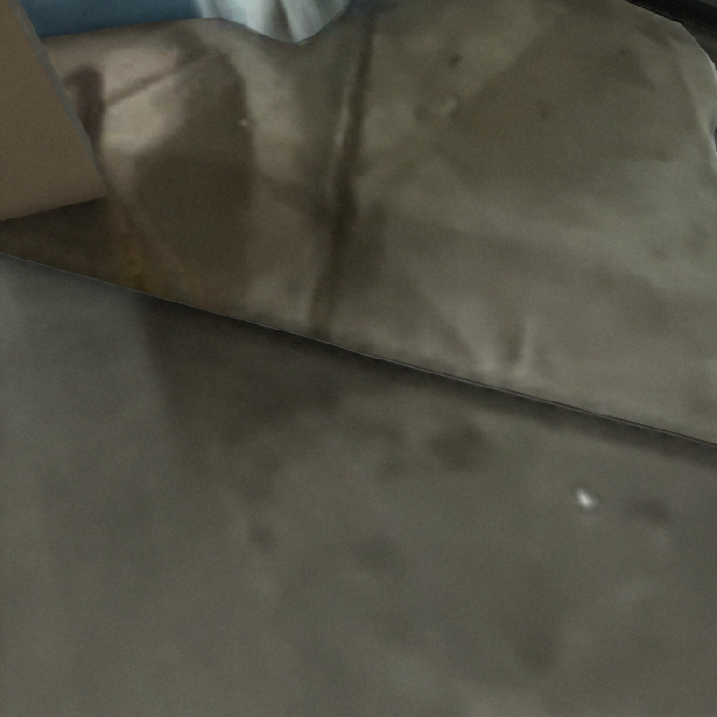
Report the depth value at pixel (645, 118). A rough figure will do. Tell me briefly.
Around 28cm.

So is pixel (121, 131) further from the camera than 40cm, would you say? Return a boolean.
False

distance from camera to pixel (93, 169)? A rough figure will do. Tell me briefly.
22cm from the camera.

Pixel (358, 101): less than 20cm from camera? Return a boolean.
False

What depth would a depth sensor at the camera report for pixel (23, 138)? A rough figure will do. Tell me briefly.
It's 20cm away.

